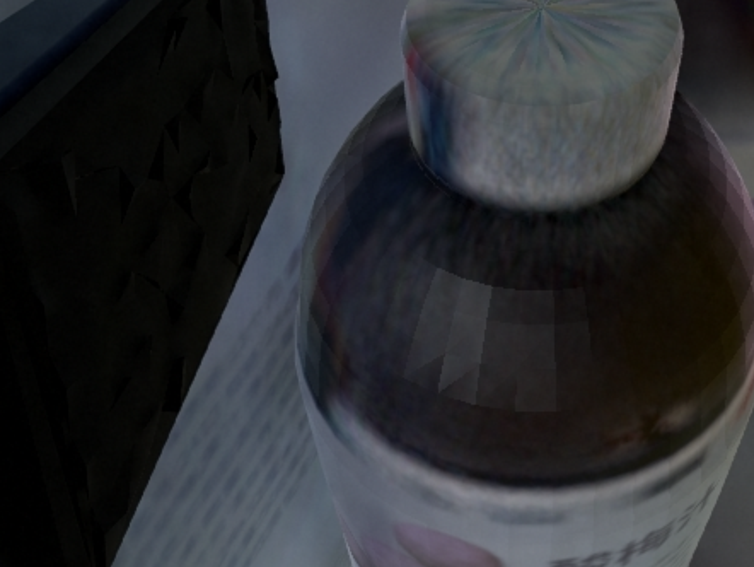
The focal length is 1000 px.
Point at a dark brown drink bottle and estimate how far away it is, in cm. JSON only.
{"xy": [550, 371], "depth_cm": 11.6}
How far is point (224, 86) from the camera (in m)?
0.075
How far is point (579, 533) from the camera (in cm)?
13.2
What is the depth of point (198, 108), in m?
0.067
